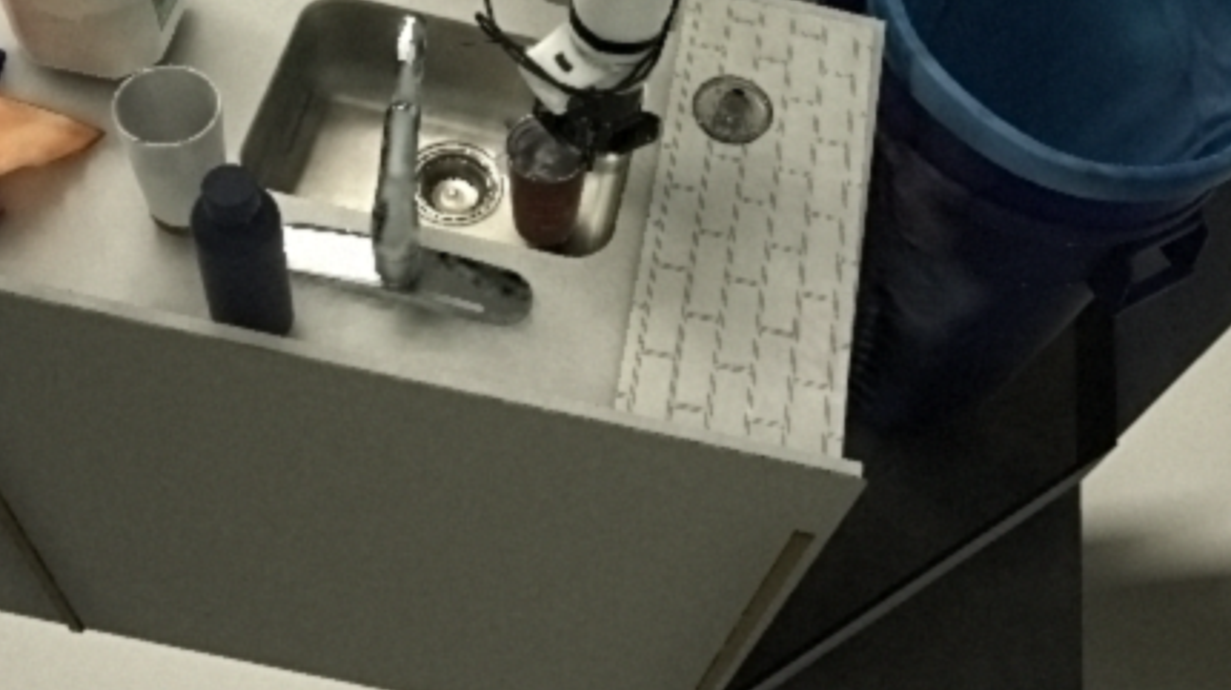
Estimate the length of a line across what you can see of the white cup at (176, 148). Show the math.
Physical size ≈ 8.3 cm
Endpoints: (132, 166), (223, 131)
Size in the image = √((223 − 132)² + (166 − 131)²) = 97 px
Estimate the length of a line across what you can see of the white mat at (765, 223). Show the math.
Physical size ≈ 22.0 cm
Endpoints: (650, 202), (858, 240)
Size in the image = √((858 − 650)² + (240 − 202)²) = 211 px
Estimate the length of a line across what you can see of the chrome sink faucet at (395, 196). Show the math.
Physical size ≈ 14.4 cm
Endpoints: (395, 100), (395, 260)
Size in the image = 260 − 100 = 160 px
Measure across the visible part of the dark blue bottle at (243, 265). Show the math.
Physical size ≈ 6.8 cm
Endpoints: (201, 272), (285, 259)
Size in the image = √((285 − 201)² + (272 − 259)²) = 85 px
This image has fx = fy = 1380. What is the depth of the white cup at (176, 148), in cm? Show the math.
Depth = focal length × physical size / size in the image = 1380 × 8.3 / 97 = 118.1 cm
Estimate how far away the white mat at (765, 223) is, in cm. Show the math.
Depth = focal length × physical size / size in the image = 1380 × 22.0 / 211 = 143.9 cm
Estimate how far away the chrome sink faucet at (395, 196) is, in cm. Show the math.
Depth = focal length × physical size / size in the image = 1380 × 14.4 / 160 = 124.2 cm
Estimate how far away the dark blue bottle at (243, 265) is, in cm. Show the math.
Depth = focal length × physical size / size in the image = 1380 × 6.8 / 85 = 110.4 cm
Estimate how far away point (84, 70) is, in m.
1.375
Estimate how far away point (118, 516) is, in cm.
153.0
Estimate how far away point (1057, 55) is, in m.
2.163
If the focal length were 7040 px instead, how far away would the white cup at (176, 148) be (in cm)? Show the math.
Depth = focal length × physical size / size in the image = 7040 × 8.3 / 97 = 602.4 cm
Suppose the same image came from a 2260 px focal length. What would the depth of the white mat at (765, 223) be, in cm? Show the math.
Depth = focal length × physical size / size in the image = 2260 × 22.0 / 211 = 235.6 cm
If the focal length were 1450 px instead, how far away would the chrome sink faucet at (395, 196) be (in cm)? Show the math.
Depth = focal length × physical size / size in the image = 1450 × 14.4 / 160 = 130.5 cm
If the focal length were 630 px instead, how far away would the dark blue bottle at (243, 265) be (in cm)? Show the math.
Depth = focal length × physical size / size in the image = 630 × 6.8 / 85 = 50.4 cm
